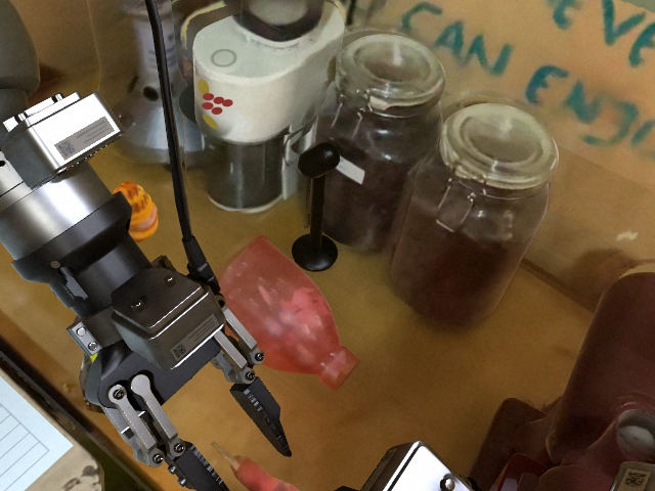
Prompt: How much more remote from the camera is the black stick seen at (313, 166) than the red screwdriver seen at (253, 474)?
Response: about 21.6 cm

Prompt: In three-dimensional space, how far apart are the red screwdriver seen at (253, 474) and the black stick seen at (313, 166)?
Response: about 30.7 cm

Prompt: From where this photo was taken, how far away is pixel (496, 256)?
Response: about 60.3 cm

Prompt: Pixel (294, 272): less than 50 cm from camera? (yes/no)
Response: no

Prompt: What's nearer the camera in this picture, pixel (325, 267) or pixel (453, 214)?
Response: pixel (453, 214)

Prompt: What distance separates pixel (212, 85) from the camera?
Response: about 59.7 cm

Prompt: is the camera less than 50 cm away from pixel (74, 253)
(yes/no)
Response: yes

